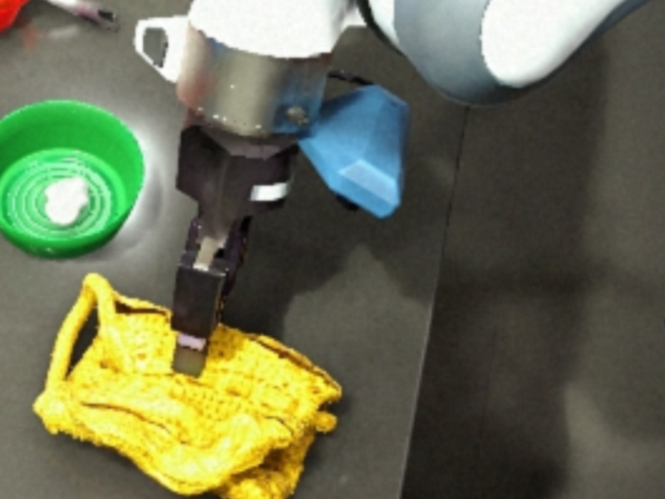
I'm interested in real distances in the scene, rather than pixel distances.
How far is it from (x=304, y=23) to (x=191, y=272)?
0.155 metres

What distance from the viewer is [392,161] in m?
0.756

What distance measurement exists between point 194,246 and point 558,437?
1.218 meters

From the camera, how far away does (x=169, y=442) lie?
806 millimetres

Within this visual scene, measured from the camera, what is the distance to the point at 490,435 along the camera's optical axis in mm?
1912

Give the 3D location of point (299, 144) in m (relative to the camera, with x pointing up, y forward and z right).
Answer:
(0.061, 0.773, -0.020)

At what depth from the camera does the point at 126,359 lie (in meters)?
0.841

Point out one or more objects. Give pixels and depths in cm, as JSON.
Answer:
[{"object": "small green bowl", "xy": [21, 216], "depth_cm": 93.7}]

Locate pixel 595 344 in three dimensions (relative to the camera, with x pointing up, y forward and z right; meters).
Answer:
(-0.147, 2.014, 0.396)

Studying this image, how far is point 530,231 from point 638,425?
1.155ft

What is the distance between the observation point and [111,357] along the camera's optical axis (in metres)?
0.846

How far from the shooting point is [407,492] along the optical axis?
1847mm

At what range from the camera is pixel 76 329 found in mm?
872

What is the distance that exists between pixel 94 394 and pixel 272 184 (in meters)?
0.182

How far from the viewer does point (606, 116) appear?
2243mm
